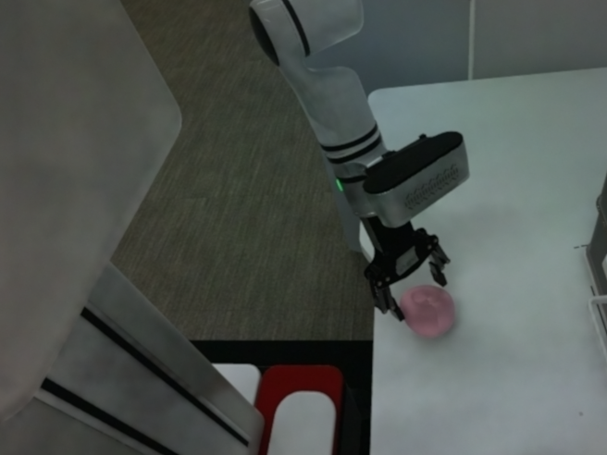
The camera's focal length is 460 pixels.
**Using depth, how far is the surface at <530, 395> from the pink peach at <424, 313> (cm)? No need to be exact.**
~14 centimetres

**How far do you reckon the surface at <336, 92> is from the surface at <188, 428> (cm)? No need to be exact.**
~57 centimetres

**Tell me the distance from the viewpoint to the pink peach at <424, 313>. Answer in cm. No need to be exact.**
~52 centimetres

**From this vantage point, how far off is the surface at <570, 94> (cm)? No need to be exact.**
~75 centimetres

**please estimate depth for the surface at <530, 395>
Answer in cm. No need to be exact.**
~48 centimetres

